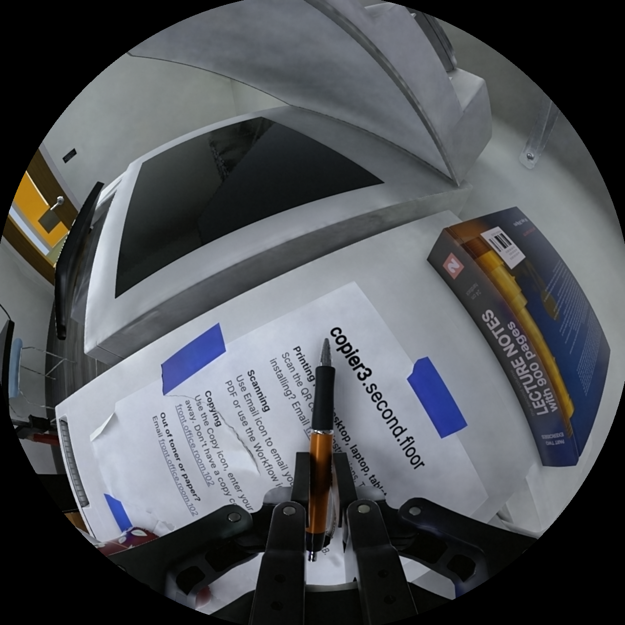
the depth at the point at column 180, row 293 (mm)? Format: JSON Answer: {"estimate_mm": 154}
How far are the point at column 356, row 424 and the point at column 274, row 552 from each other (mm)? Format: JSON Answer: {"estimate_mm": 97}
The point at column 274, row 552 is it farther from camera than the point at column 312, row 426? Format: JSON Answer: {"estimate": false}
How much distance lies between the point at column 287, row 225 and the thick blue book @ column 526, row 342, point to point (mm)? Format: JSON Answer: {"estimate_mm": 213}
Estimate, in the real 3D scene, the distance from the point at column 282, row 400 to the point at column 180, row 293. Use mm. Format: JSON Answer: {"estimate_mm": 113}
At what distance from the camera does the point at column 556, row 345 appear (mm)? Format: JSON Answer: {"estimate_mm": 96}
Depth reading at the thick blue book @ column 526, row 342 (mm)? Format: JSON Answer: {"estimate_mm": 103}
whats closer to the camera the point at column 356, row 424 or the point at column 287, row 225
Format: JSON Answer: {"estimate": "point at column 356, row 424"}
